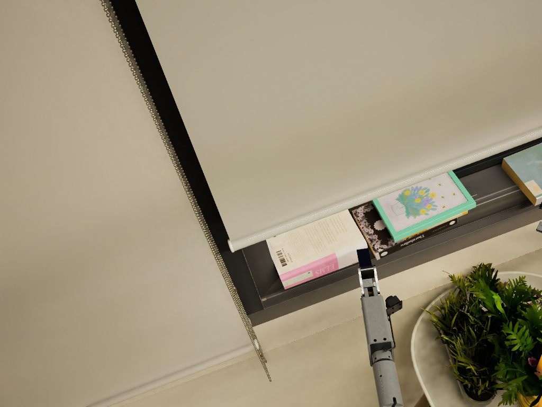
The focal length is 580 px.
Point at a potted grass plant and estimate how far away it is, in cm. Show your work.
Location: (451, 326)
Opposite edges: (443, 302), (492, 400)
Apparent size = √((492 − 443)² + (400 − 302)²) = 110 px
Real size ≈ 22.0 cm
Distance = focal length × real size ÷ apparent size = 580 × 22.0 ÷ 110 = 116.0 cm
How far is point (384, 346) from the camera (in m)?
1.017
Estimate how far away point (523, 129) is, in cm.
96.4
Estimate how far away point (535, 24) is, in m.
0.807
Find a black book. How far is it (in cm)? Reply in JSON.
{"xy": [372, 227], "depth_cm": 130.0}
